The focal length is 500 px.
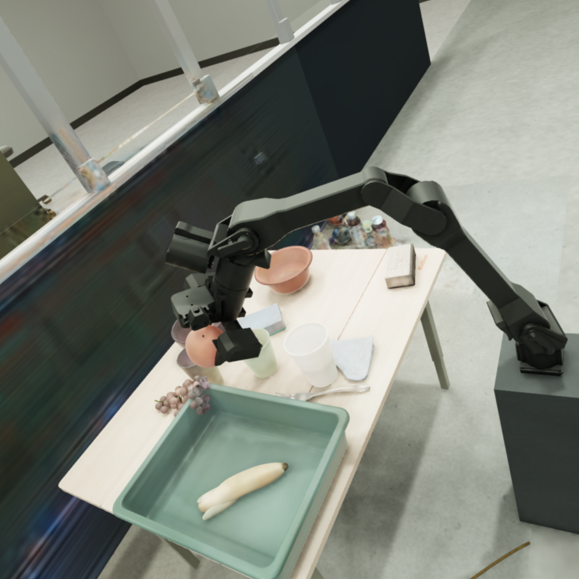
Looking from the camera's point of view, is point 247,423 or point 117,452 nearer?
point 247,423

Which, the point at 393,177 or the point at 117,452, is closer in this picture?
the point at 393,177

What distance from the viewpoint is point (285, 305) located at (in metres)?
1.24

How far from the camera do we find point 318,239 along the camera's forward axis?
2124mm

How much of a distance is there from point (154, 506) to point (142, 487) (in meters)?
0.05

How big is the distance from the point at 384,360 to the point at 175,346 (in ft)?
1.84

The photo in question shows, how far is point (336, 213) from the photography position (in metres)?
0.67

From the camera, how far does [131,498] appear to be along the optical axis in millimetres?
866

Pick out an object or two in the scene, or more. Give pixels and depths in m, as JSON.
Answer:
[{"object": "bottle", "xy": [383, 236], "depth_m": 1.990}, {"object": "half peeled banana", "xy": [249, 484], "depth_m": 0.831}, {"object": "white round cup", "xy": [313, 355], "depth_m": 0.912}, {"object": "grey blue cloth", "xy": [344, 350], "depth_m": 1.012}, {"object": "grapes", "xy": [193, 388], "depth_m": 0.983}, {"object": "metal utensil", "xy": [354, 388], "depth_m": 0.941}]

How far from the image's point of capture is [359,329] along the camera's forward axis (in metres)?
1.07

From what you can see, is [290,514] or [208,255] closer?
[208,255]

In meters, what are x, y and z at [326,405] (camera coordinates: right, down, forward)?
(0.064, 0.197, 0.846)

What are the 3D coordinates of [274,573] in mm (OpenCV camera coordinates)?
(-19, 372, 661)

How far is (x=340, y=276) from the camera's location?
124.4 centimetres

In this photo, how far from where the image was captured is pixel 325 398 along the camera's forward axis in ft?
3.13

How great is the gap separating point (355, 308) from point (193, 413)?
0.42 m

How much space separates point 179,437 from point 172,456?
37mm

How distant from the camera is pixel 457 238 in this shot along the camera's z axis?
0.68m
